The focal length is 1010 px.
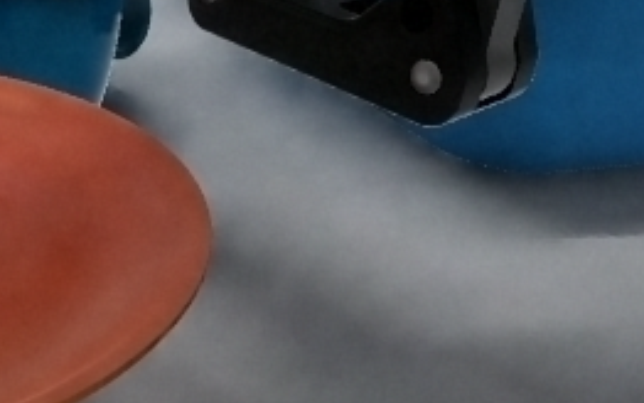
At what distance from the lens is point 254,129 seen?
11.60 inches

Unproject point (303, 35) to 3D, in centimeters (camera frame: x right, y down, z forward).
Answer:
(-0.3, -2.9, 17.4)

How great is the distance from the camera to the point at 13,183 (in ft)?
0.45

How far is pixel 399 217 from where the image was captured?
0.26 metres

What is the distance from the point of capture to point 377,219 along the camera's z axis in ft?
0.83

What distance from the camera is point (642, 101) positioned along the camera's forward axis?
29.5 centimetres

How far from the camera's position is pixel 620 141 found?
302 millimetres

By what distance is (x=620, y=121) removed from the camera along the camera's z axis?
0.30 m

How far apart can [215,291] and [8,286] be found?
0.10 m

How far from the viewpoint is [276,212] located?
0.812 ft

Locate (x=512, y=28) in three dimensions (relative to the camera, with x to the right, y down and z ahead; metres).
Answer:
(0.030, -0.028, 0.169)

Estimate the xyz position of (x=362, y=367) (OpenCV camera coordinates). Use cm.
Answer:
(0.7, 3.0, 19.5)

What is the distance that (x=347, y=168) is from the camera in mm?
279

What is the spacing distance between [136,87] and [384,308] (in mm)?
132

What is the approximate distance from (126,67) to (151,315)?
0.23 metres
